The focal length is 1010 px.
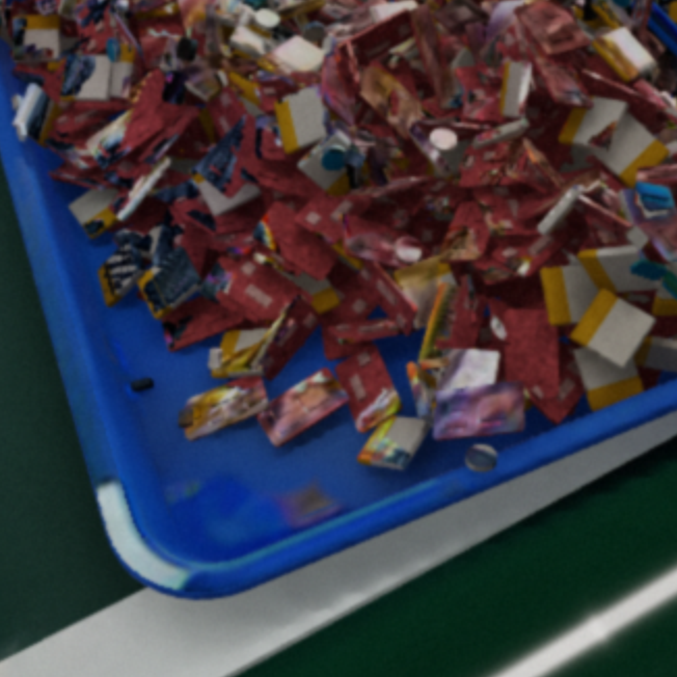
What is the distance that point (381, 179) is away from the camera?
0.338 metres

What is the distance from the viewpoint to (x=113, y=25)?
0.397 meters

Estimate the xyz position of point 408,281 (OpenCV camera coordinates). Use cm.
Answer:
(2.3, -1.9, 32.7)

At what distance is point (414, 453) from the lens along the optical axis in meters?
0.312

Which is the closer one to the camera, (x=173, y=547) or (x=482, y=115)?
(x=173, y=547)

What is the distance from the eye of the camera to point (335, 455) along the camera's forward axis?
1.070 feet

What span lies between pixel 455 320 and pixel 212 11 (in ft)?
0.514

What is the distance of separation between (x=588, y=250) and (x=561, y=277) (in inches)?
0.60

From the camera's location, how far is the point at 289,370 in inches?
13.65

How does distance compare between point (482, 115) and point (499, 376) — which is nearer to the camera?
point (499, 376)

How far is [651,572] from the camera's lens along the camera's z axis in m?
0.304

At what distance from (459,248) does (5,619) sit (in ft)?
0.592

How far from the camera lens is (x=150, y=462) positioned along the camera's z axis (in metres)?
0.327

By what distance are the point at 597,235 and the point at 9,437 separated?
0.208 metres

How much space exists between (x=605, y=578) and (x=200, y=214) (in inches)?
7.21

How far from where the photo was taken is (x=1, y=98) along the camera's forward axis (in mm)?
406

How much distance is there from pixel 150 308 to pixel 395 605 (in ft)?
0.424

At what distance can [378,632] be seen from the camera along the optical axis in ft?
0.988

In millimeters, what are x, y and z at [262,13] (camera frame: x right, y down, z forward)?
(-29, -126, 390)

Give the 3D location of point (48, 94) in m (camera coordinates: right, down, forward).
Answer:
(-0.115, -0.099, 0.416)
